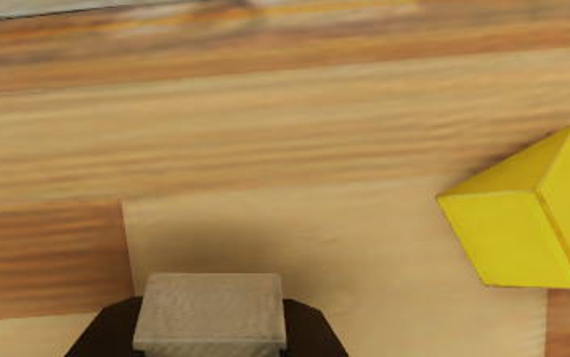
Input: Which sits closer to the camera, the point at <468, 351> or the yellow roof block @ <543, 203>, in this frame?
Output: yellow roof block @ <543, 203>
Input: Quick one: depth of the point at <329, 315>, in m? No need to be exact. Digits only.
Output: 0.20
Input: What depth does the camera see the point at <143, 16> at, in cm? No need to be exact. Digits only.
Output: 17
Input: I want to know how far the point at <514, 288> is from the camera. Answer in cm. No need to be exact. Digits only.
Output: 20
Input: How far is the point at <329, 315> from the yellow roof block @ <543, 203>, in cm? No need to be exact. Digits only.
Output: 6
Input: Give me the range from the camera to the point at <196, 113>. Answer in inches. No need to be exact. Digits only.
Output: 7
